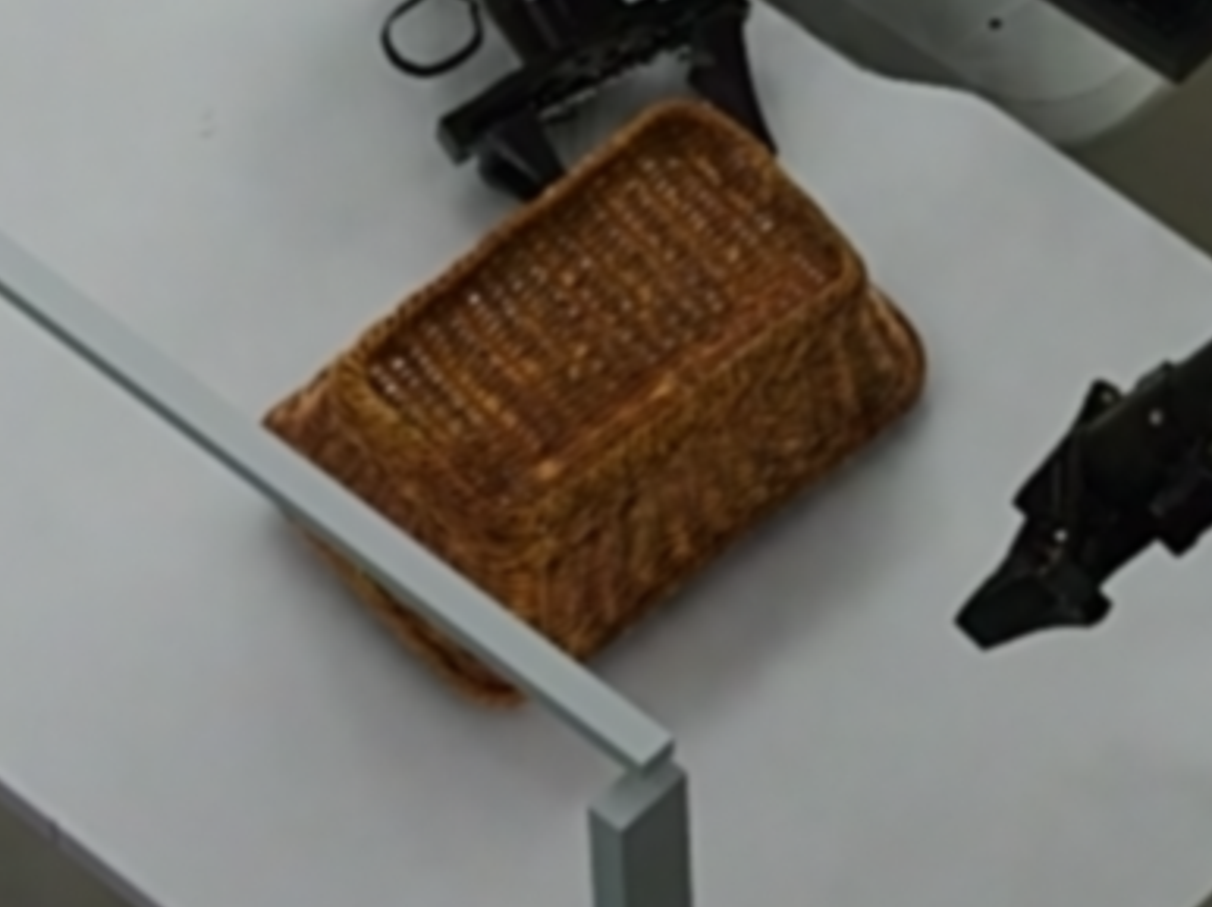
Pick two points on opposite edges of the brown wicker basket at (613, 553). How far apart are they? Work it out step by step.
True size ≈ 18.4 cm
Edges: (482, 238), (726, 552)
Size in the image = √((726 - 482)² + (552 - 238)²) = 398 px
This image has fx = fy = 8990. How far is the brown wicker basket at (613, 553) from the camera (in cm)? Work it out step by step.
Depth = focal length × true size / size in the image = 8990 × 18.4 / 398 = 415.6 cm
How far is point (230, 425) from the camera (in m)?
3.600
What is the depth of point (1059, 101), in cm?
455.1
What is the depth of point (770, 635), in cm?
411.9
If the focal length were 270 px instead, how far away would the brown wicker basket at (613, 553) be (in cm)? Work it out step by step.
Depth = focal length × true size / size in the image = 270 × 18.4 / 398 = 12.5 cm
